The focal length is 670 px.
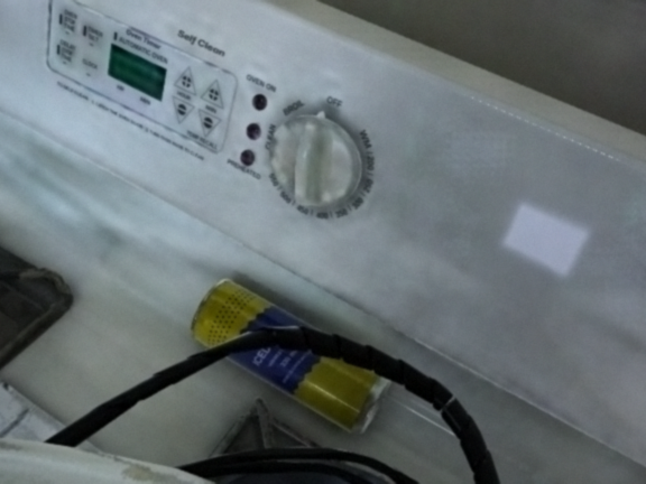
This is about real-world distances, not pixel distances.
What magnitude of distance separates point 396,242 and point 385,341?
12.4 cm

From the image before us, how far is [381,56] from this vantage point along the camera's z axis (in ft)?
1.13

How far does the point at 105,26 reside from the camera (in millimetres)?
418

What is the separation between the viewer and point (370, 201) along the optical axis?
0.38m

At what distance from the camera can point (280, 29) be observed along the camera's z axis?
36.4 centimetres

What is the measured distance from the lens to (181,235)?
536mm

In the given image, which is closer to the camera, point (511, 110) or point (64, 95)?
point (511, 110)

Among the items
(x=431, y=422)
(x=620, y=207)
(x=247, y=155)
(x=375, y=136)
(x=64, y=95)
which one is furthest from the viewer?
(x=431, y=422)

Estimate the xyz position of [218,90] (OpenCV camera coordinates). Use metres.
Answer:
(-0.063, -0.091, 0.397)

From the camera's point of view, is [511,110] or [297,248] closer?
[511,110]

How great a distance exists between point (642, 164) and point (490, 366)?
5.53 inches

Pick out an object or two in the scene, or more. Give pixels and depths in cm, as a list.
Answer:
- oven knob [329,173]: 36.8 cm

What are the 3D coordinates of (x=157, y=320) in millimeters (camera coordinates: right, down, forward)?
(-134, 64, 540)

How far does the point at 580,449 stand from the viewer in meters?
0.44

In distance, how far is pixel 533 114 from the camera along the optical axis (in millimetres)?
323

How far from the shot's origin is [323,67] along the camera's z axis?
14.22 inches

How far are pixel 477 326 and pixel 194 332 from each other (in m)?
0.23

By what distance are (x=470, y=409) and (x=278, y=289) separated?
16.6 centimetres
